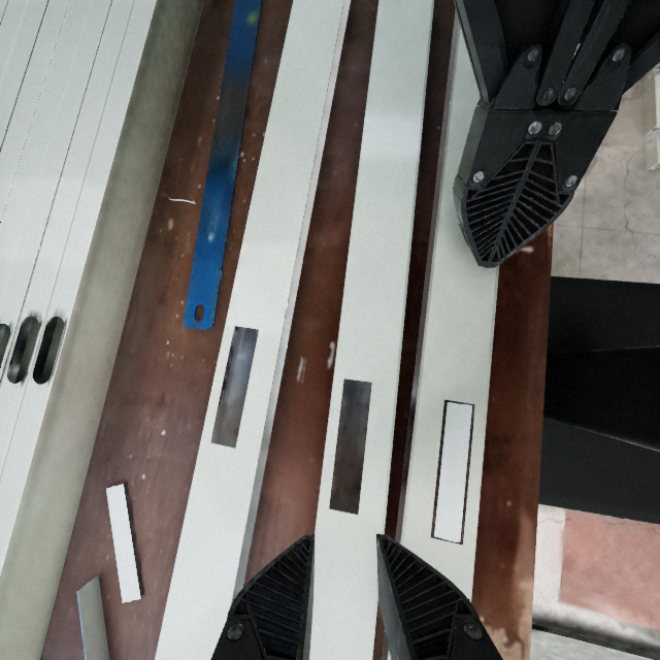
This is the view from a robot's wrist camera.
Operator: i need the depth for the blue saw blade @ x=210, y=221
Report lengths in mm.
Robot: 218 mm
Operator: i need the depth for the long white metal profile @ x=33, y=487
Report lengths in mm.
Robot: 171 mm
Operator: i need the depth for pixel x=603, y=290
Report lengths in mm.
Robot: 686 mm
Operator: i need the depth for pixel x=400, y=213
Report lengths in mm.
Robot: 182 mm
Operator: i need the depth for pixel x=102, y=31
Report lengths in mm.
Robot: 205 mm
Operator: i need the depth for pixel x=465, y=528
Report lengths in mm.
Robot: 154 mm
